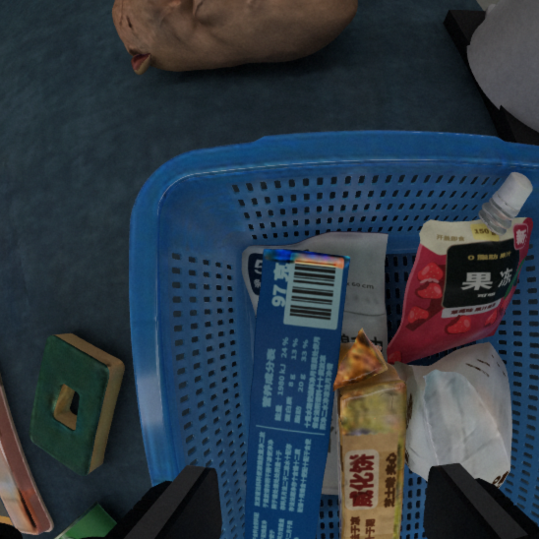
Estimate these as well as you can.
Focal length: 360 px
**Should you shift left or right to be lined up with the red jelly drink pouch located at (454, 275)?**
Right

**Measure the sideways offset of the pink case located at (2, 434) from the jaws. Give it in cm.**
Left: 31.1 centimeters

**Camera view: the blue biscuit box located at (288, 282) left or right of the gripper?**
Left

**Is the blue basket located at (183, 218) less than 7 centimeters away from the gripper tips or not? (yes/no)**
No

**Which side of the fingers is the yellow biscuit pack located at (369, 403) on, and how far over (cm)?**
Right: 2.6 centimeters

**What's the depth to the yellow biscuit pack (cm)?**
About 18.0 centimeters

**Relative to my gripper, is the spot at pixel (146, 76) on the left or the right?**
Left

**How far does the hand need to go straight ahead to be even with the red jelly drink pouch located at (454, 275) (cm)?**
About 12.1 centimeters

